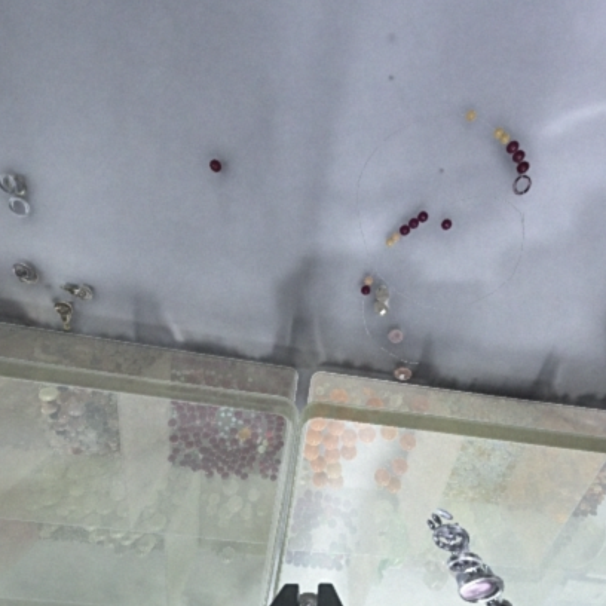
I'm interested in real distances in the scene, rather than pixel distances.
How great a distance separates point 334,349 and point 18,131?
13.6 centimetres

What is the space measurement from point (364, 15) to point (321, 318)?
9.9 cm

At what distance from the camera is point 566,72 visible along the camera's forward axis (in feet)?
0.34

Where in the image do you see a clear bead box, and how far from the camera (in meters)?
(45, 514), 0.111 meters

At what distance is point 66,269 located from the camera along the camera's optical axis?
13.2 centimetres

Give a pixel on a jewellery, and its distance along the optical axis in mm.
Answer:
(483, 580), 98 mm

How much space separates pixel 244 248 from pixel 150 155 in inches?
1.70

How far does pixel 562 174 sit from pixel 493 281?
4.3 cm

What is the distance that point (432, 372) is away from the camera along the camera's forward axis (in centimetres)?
13.0

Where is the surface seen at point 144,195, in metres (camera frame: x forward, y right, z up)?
(0.123, -0.056, 0.036)

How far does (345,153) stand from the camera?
114 millimetres

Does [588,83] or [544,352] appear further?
[544,352]

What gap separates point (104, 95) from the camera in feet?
0.38

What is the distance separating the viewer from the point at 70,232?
0.13 metres

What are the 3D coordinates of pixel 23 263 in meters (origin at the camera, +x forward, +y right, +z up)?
(0.132, -0.108, 0.012)

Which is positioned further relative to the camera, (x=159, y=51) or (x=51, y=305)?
(x=51, y=305)

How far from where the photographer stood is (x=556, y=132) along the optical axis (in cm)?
10.7

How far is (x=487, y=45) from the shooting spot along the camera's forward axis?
10.4 centimetres
